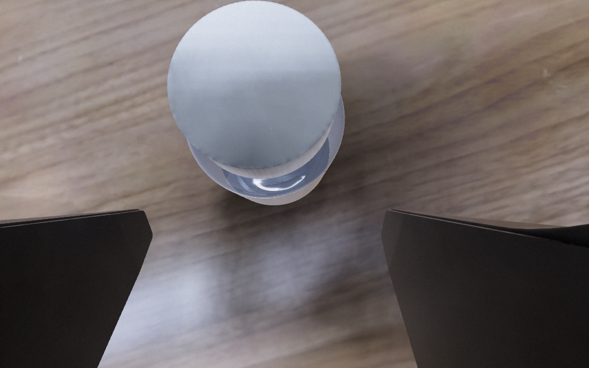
How much approach distance remains between the fingertips and the spot at 165,182 in millimeters?
Answer:
40 millimetres
How far forward is the spot at 509,134, measured from the fingertips along where the gripper points in millimeters?
Answer:
54 millimetres
Determine how far the end effector tips are from the spot at 348,218. Answer in millimeters.
Answer:
51 millimetres
what's the side-to-side gap from the fingers to the spot at 165,182
Answer in millimeters.
Answer:
45 millimetres left
